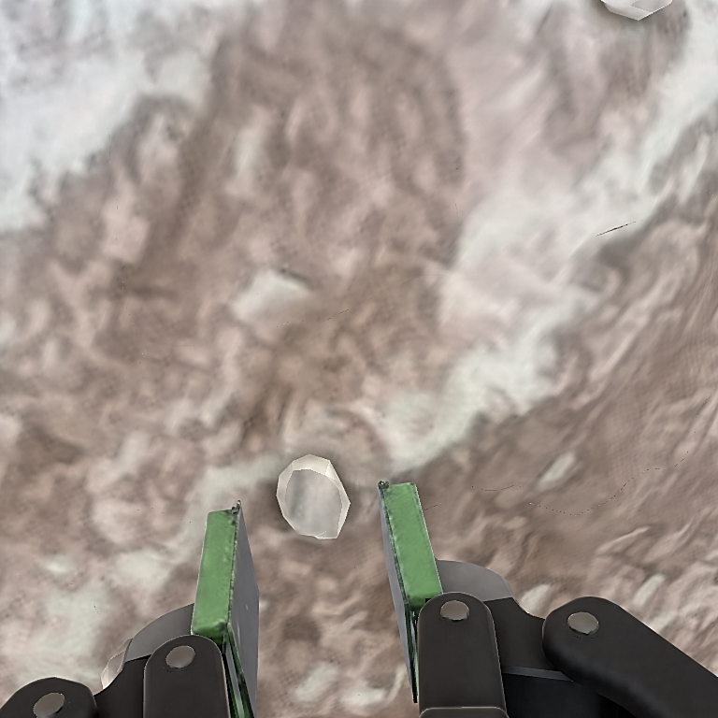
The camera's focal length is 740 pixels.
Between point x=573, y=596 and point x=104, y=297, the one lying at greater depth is point x=573, y=596.
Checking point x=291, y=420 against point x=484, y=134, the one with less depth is point x=484, y=134.
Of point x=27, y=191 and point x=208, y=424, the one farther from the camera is point x=208, y=424.
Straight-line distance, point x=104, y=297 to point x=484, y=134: 8 cm.
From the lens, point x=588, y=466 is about 19 cm away.
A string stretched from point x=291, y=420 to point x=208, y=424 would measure 2 cm.
